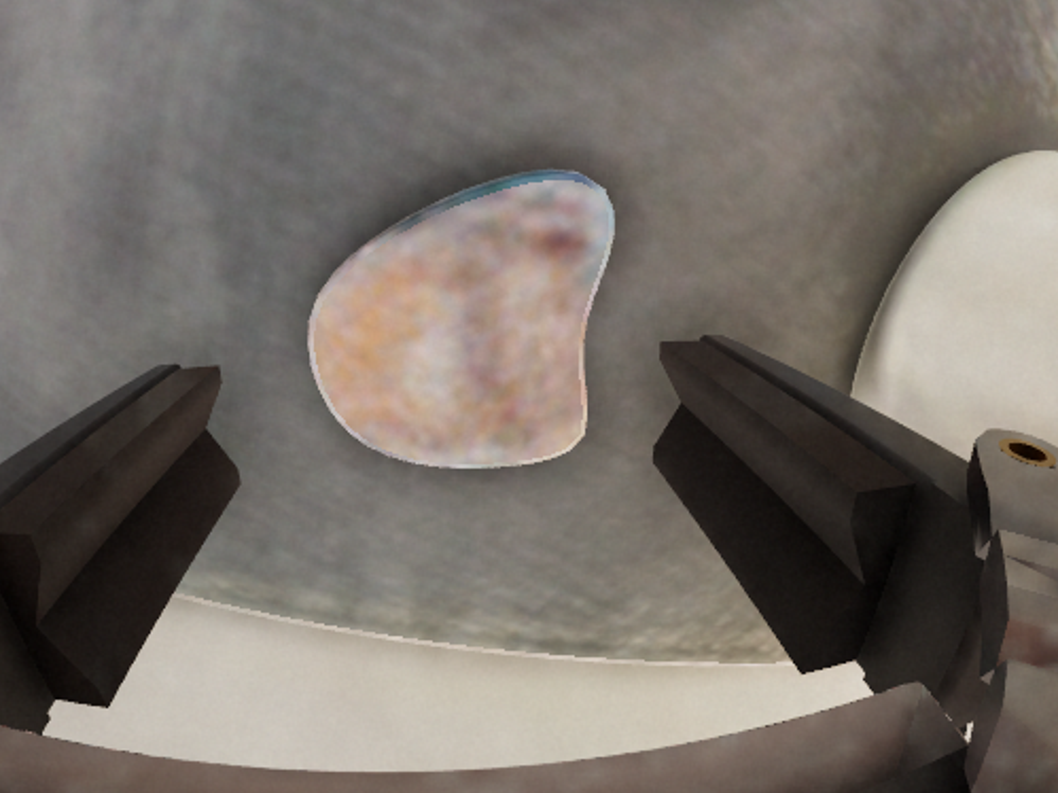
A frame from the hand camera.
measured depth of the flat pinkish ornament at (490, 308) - 11 cm
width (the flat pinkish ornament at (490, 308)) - 5 cm
